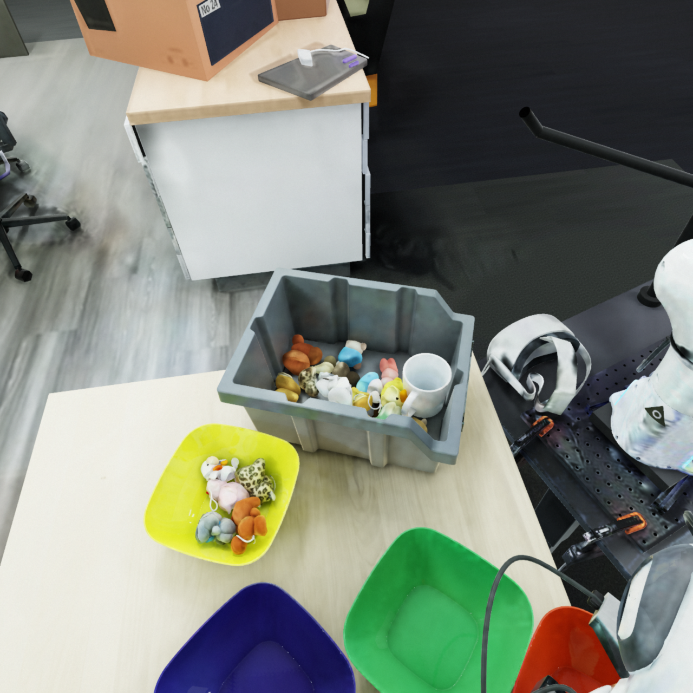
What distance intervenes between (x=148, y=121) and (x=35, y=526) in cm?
136.5

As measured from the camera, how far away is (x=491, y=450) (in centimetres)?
83.5

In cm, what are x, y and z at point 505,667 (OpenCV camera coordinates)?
(19.1, 38.5, 59.9)

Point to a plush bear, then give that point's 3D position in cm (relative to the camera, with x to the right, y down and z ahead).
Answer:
[350,358], at (0.6, 2.1, 91.0)

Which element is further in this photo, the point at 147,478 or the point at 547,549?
the point at 147,478

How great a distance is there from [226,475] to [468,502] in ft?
1.24

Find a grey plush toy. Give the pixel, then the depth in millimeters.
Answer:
(210, 523), 730 millimeters

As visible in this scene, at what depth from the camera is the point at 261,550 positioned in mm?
708

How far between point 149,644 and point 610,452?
0.83m

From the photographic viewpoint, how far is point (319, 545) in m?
0.75

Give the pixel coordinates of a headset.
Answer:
(538,334)

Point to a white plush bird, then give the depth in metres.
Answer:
[208, 470], 0.781 metres

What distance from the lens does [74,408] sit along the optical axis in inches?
36.24

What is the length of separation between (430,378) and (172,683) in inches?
22.55

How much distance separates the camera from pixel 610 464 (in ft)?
3.02

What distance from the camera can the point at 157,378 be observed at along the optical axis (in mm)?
2055

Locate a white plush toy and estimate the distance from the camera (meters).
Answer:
(334, 390), 0.815 meters

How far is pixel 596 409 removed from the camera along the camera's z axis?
97.0cm

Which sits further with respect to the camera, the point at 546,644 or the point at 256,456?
the point at 256,456

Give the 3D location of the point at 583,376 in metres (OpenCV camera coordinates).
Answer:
(0.504, 0.063, 1.060)

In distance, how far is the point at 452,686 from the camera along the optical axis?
62.8cm

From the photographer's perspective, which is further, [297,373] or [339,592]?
[297,373]

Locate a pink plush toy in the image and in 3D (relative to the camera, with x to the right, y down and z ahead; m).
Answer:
(233,491), at (-0.172, 0.220, 0.760)
